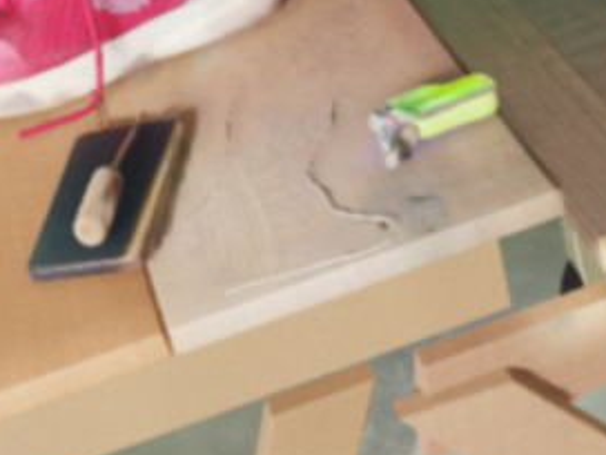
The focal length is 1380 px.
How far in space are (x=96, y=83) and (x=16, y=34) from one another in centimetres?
6.9

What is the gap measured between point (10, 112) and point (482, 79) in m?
0.365

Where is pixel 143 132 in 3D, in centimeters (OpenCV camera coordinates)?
(-11.1, -6.6, 96.2)

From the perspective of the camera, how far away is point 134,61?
3.449ft

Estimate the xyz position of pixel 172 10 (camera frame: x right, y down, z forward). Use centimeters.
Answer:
(-9.8, -16.3, 104.5)

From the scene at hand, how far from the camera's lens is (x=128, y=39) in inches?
41.04

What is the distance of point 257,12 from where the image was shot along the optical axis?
1066 mm

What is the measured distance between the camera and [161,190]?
0.899 m

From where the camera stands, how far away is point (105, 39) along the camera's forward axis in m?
1.038

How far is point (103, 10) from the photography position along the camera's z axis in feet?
3.378

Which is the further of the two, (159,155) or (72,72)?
(72,72)

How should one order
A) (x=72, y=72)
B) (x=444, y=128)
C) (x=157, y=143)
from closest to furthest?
(x=444, y=128), (x=157, y=143), (x=72, y=72)

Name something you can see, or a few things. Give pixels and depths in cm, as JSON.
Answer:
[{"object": "awl", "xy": [99, 199], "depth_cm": 86.8}]

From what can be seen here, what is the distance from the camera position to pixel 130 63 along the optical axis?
1.051m

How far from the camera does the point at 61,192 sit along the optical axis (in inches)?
36.41

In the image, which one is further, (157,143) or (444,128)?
(157,143)

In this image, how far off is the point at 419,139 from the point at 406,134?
0.013 metres

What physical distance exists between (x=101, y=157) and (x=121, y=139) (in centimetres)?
2.2
